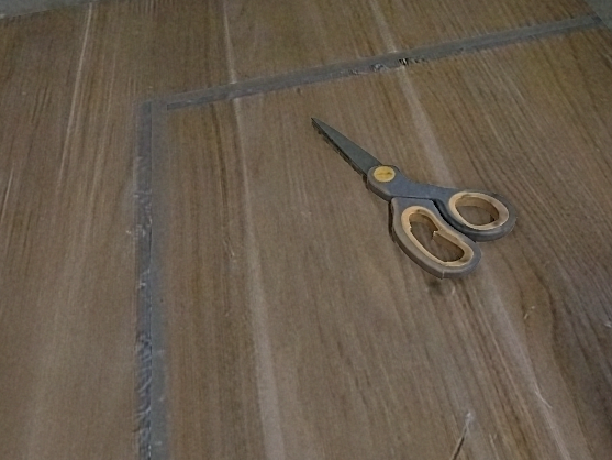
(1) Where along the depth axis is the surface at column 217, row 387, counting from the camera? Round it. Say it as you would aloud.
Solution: thirty-six centimetres
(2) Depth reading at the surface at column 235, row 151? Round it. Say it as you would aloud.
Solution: forty-nine centimetres
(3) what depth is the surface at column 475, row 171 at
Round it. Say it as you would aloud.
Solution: forty-five centimetres
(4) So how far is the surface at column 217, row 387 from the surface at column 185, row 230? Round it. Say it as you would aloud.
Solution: fourteen centimetres
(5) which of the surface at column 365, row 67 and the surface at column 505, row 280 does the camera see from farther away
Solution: the surface at column 365, row 67
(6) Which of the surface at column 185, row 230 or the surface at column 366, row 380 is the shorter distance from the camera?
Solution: the surface at column 366, row 380
